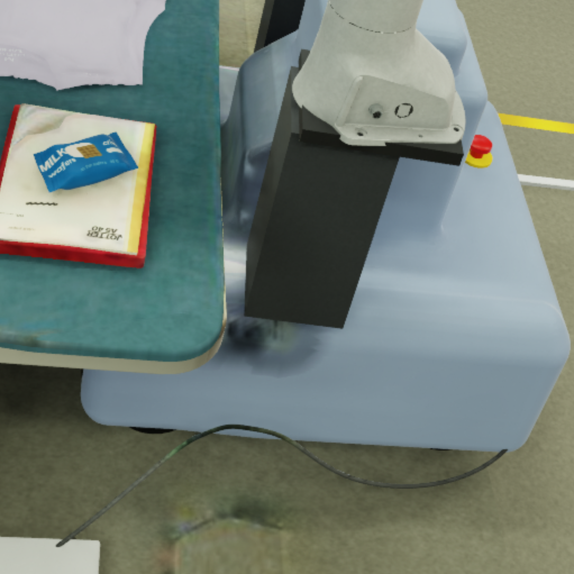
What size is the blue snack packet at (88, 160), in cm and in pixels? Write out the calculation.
Actual size ≈ 10.0 cm
Endpoints: (40, 172), (127, 151)
Size in pixels = √((127 − 40)² + (172 − 151)²) = 89 px
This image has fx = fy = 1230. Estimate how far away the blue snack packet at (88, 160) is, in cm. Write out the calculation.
Distance = focal length × actual size ÷ size in pixels = 1230 × 10.0 ÷ 89 = 138.2 cm
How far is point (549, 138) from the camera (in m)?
2.849
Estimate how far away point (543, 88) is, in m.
3.012
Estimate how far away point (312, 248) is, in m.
1.623
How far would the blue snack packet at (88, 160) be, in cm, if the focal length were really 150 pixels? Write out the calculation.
Distance = focal length × actual size ÷ size in pixels = 150 × 10.0 ÷ 89 = 16.9 cm
